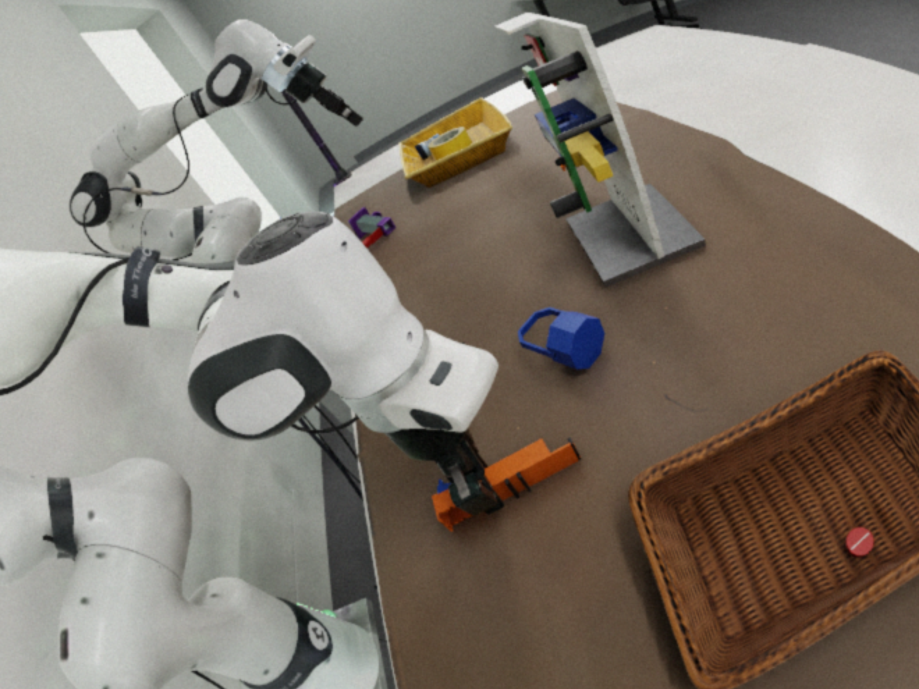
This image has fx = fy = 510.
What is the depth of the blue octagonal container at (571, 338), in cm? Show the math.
True size: about 6.1 cm
Edges: (554, 360), (568, 312)
Apparent size = sqrt((568 - 554)^2 + (360 - 312)^2) = 50 px
Depth = focal length * true size / apparent size = 510 * 6.1 / 50 = 62.2 cm
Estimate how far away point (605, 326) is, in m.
0.638
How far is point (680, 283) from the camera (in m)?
0.619
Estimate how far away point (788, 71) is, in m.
0.848
